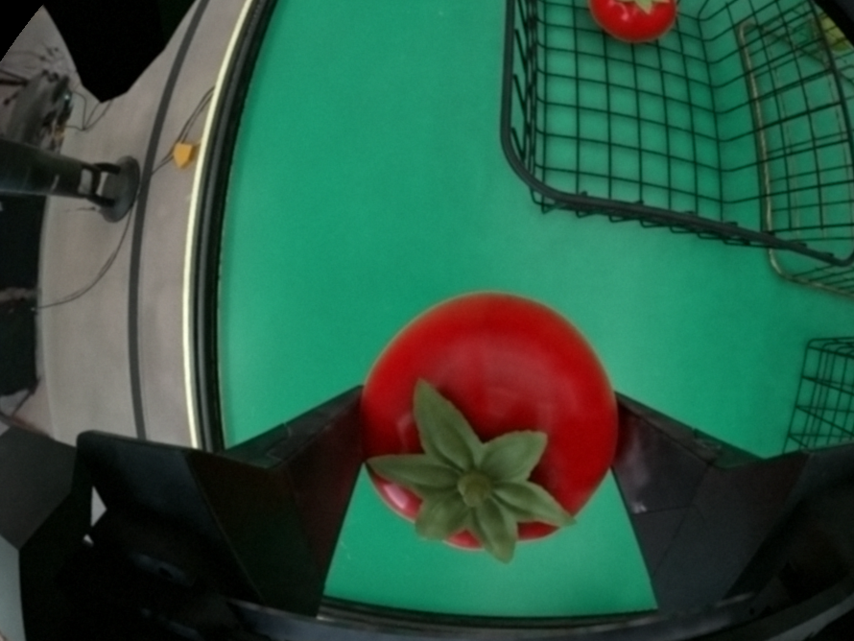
Which way to the copper-coloured wire basket at (815, 285) from the tool tip, left or right?
Answer:
Right.
If the end effector wanted to touch the black wire basket at (682, 222), how should it shift along each of its own axes?
Answer:
3.4 inches to the right, 2.2 inches up, 2.1 inches forward.
how much further forward from the fingertips to the copper-coloured wire basket at (815, 285)
Answer:
6.3 inches.
up or down in the picture so the gripper points at the copper-coloured wire basket at (815, 285)
Answer:
Up.
